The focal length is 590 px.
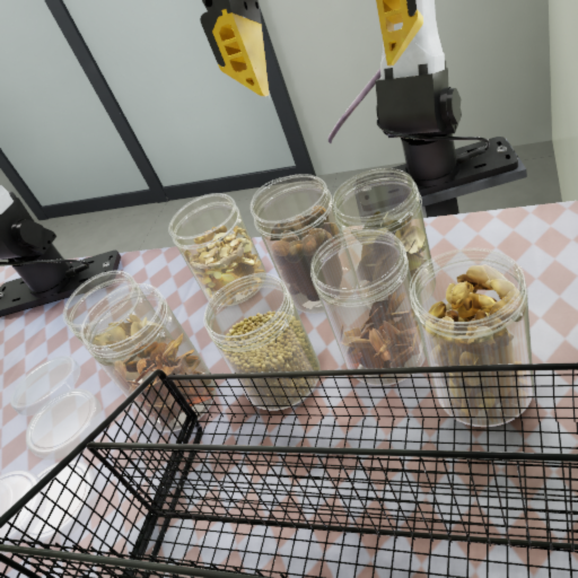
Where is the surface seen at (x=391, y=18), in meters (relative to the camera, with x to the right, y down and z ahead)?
(0.070, -0.185, 0.405)

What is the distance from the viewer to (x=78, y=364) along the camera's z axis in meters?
0.731

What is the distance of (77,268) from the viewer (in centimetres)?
84.2

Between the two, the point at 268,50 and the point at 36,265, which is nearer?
the point at 36,265

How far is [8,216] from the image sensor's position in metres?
0.759

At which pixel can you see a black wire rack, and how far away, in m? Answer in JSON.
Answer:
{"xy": [172, 569], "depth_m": 0.293}

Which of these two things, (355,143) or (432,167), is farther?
(355,143)

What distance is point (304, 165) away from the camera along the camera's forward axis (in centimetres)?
237.3

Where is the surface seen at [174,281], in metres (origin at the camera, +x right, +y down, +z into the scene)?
(-0.154, -0.010, 0.794)

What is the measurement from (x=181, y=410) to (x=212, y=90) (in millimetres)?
1906

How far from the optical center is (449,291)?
1.561 feet

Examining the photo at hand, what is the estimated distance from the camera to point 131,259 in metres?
0.870

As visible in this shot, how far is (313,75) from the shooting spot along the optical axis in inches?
83.70

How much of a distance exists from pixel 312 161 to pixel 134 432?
1908 millimetres

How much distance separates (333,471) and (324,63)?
1842mm

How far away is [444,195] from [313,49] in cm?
150.1

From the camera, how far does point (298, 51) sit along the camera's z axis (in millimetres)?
2076

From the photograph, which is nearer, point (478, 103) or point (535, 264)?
point (535, 264)

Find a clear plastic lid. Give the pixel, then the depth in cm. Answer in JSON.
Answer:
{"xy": [33, 385], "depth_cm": 69.8}
